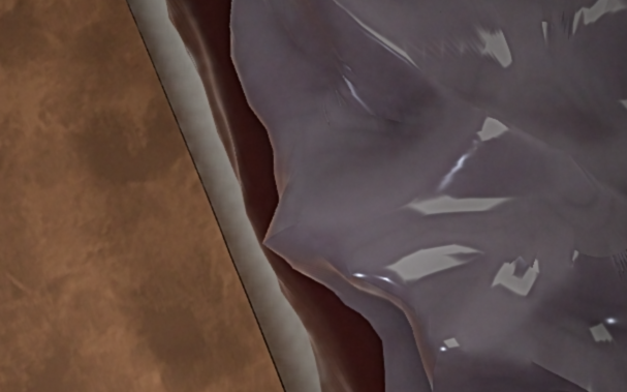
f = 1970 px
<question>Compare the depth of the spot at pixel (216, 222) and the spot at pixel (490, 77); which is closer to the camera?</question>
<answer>the spot at pixel (490, 77)</answer>
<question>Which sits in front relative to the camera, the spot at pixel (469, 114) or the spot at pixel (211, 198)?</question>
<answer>the spot at pixel (469, 114)</answer>
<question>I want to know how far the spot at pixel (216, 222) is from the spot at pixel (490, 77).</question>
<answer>16.1 cm</answer>
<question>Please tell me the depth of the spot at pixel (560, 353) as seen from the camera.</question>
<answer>45.5 cm</answer>
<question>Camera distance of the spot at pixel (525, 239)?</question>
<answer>45.1 cm</answer>
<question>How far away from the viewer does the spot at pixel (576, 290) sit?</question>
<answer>45.2 cm</answer>
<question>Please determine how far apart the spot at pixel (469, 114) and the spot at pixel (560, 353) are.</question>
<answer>5.9 cm</answer>
